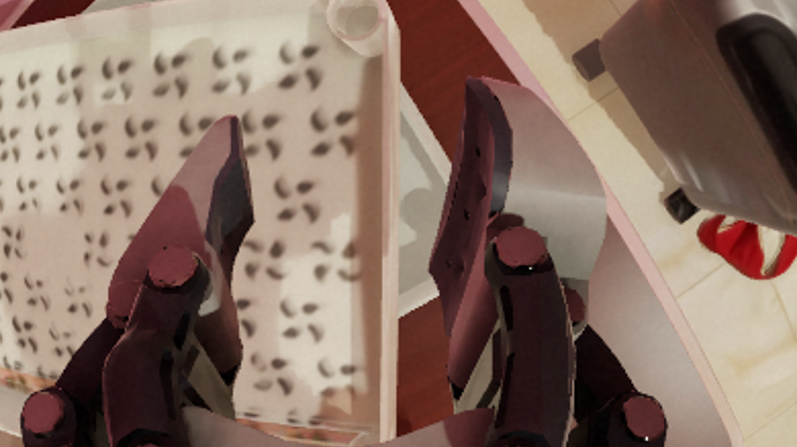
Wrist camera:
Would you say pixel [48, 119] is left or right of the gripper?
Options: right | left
left
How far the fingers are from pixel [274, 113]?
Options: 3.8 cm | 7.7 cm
7.7 cm
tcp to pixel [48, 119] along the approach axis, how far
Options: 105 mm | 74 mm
74 mm
